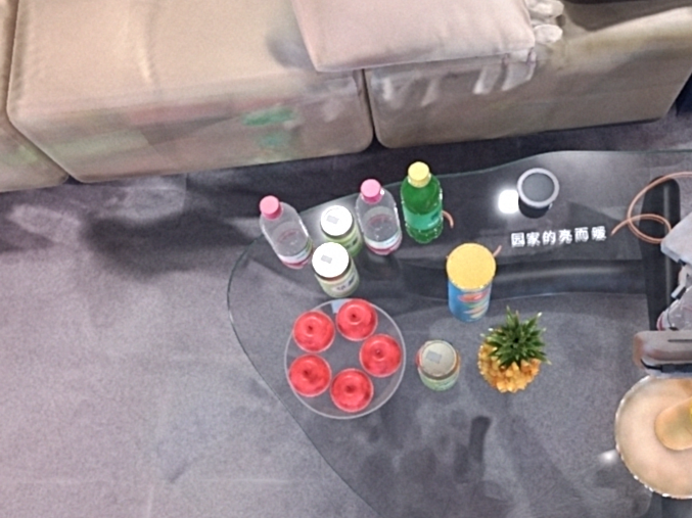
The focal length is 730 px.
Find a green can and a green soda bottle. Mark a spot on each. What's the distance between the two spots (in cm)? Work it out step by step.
Green can: pixel (434, 365), depth ~ 112.9 cm
Green soda bottle: pixel (418, 220), depth ~ 118.4 cm
Difference across the image ~ 23.4 cm
Depth difference = 118.4 - 112.9 = 5.5 cm
Straight-line distance = sqrt(difference across the image**2 + depth difference**2) = sqrt(23.4**2 + 5.5**2) = 24.0 cm
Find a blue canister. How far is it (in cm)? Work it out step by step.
Pixel: (466, 287)
Edges: (448, 283), (491, 283)
Size in pixels = 491 - 448 = 43 px
True size ~ 6.6 cm
Distance = focal length * true size / size in pixels = 730 * 6.6 / 43 = 112.0 cm
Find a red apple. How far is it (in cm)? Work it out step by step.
Pixel: (316, 328)
Edges: (293, 332), (335, 332)
Size in pixels = 335 - 293 = 42 px
True size ~ 6.9 cm
Distance = focal length * true size / size in pixels = 730 * 6.9 / 42 = 119.9 cm
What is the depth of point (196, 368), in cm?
167.2
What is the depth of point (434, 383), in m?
1.161
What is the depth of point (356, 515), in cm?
156.2
